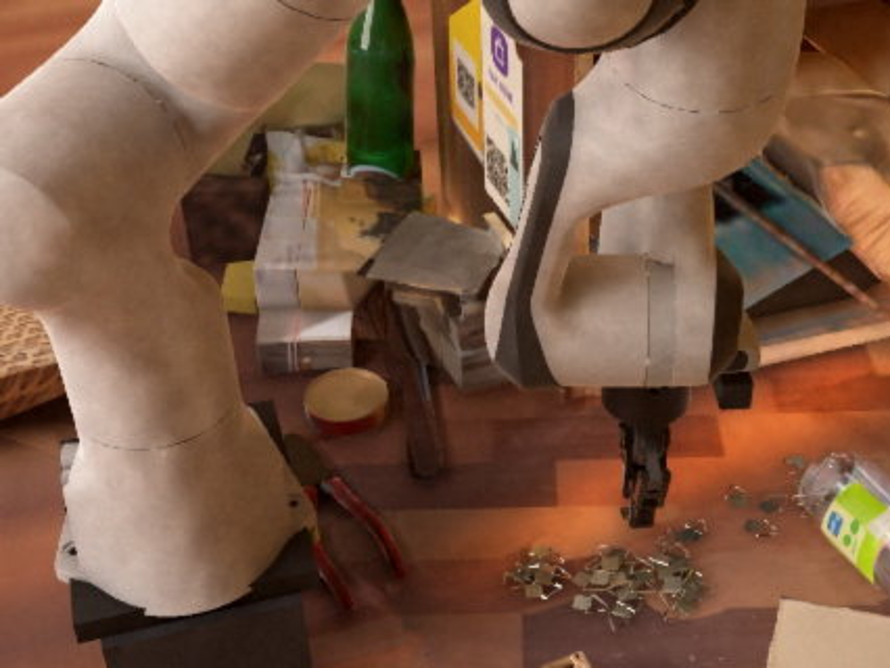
[request] How long is the small white carton at pixel (278, 332) from one end to the other? Measure in metres. Tell me briefly.
[reply] 0.10 meters, roughly.
[request] To grasp the round lid at pixel (358, 406), what opening width is needed? Measure in metres. Tell me briefly.
[reply] 0.08 meters wide.
[request] Would a 0.026 meters slot accommodate the small white carton at pixel (278, 332) widthwise? (Y/N)
[reply] N
[request] What's the z-distance of the paper parcels at pixel (824, 138) from the camera? Measure in metres. Answer in a sentence.
[reply] It's 1.29 meters away.
[request] What depth does the camera see the round lid at pixel (358, 406) at? Measure in metres. Tell me briefly.
[reply] Roughly 1.32 meters from the viewpoint.
